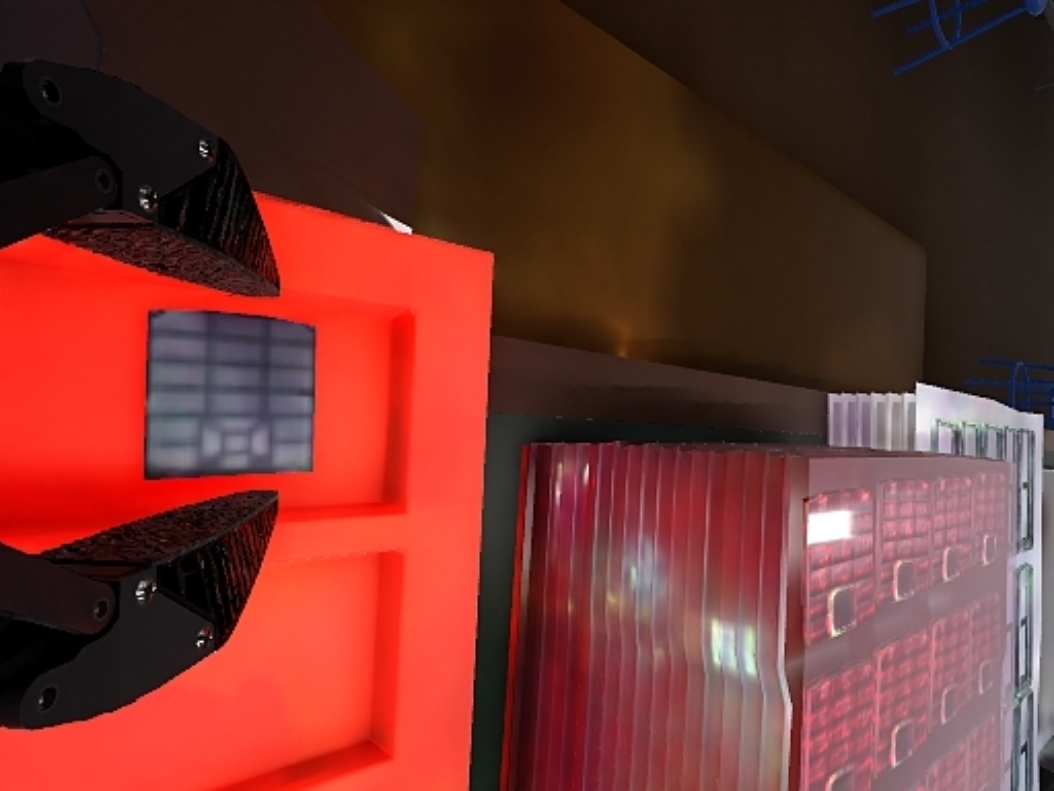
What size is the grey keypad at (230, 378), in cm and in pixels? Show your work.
Real size ≈ 5.0 cm
Endpoints: (230, 313), (230, 475)
Size in the image = 475 − 313 = 162 px
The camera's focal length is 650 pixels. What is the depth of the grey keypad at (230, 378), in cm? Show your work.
Distance from the camera = focal length × real size / size in the image = 650 × 5.0 / 162 = 20.1 cm
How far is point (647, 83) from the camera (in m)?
1.56
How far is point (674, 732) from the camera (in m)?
0.23
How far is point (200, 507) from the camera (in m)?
0.17
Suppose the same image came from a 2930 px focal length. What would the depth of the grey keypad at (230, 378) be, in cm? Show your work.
Distance from the camera = focal length × real size / size in the image = 2930 × 5.0 / 162 = 90.4 cm
